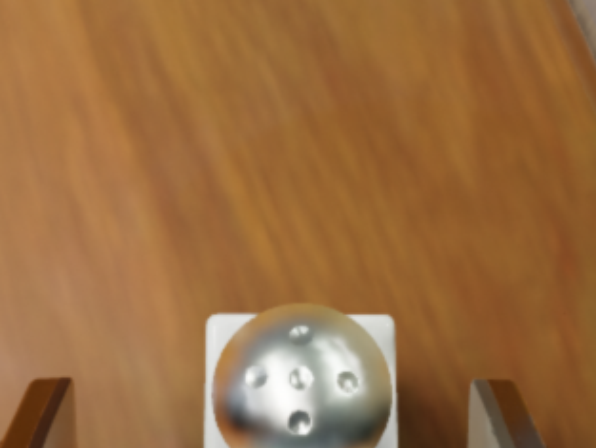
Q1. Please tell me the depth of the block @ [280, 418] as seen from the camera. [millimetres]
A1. ~174 mm

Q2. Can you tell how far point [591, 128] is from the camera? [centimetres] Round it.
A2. ~27 cm

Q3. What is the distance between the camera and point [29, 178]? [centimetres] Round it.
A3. ~27 cm

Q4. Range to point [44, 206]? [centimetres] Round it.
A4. ~26 cm

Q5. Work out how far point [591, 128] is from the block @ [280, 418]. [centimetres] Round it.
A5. ~12 cm

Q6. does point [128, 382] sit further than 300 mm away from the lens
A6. no

